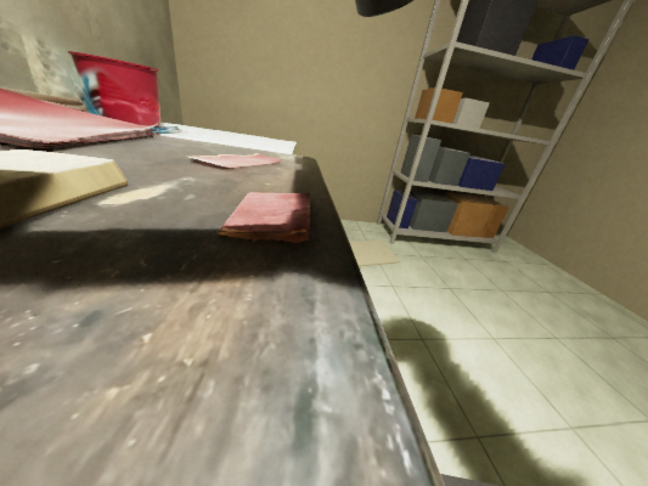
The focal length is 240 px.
[request] How far is it from the pale wooden strip at (5, 199) over to the surface at (141, 266)?
A: 76.8cm
B: 9.5cm
C: 19.0cm
D: 38.2cm
[reply] B
[request] How far is it from the surface at (368, 390) over to the surface at (174, 344)?
A: 7.0cm
B: 13.6cm
C: 3.6cm
[reply] A
[request] How far is it from the surface at (293, 186) over to the surface at (324, 349)?
A: 22.6cm
B: 11.1cm
[reply] A
[request] How far is it from the surface at (327, 446) over to the surface at (134, 182)?
A: 26.0cm
B: 12.9cm
[reply] A
[request] I'd like the distance from the camera to the pale wooden strip at (5, 199).
A: 13.9cm
B: 20.2cm
C: 9.6cm
[reply] A
